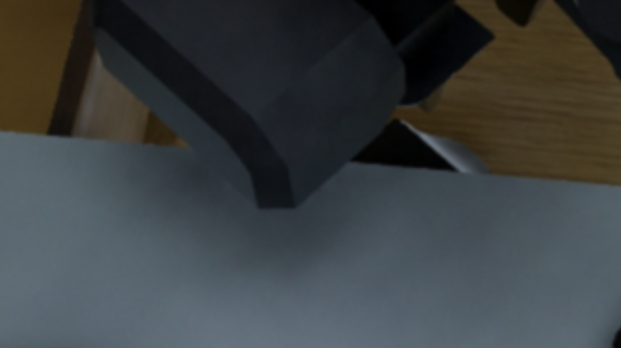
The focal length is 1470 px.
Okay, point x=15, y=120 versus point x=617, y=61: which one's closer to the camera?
Looks like point x=617, y=61.
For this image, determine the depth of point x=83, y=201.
About 35.7 cm from the camera.
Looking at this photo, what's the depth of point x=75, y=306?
Close to 34.4 cm.
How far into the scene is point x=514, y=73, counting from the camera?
About 50.9 cm.
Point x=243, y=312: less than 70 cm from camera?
yep
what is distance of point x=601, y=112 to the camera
The depth is 49.9 cm.
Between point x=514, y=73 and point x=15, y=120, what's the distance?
It's about 34.0 cm.
